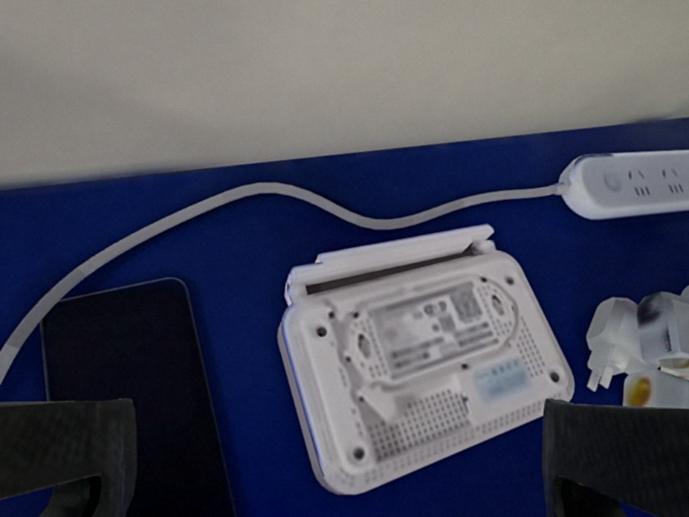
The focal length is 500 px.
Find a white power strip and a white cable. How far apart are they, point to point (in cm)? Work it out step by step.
White power strip: at (658, 181), depth ≈ 47.1 cm
White cable: at (140, 236), depth ≈ 32.5 cm
Offset in the image plane ≈ 41.8 cm
Depth offset = 47.1 - 32.5 = 14.6 cm
Straight-line distance = √(offset in the image plane² + depth offset²) = √(41.8² + 14.6²) = 44.3 cm
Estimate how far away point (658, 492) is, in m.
0.043
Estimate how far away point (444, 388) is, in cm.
31.0
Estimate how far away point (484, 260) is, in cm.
36.6
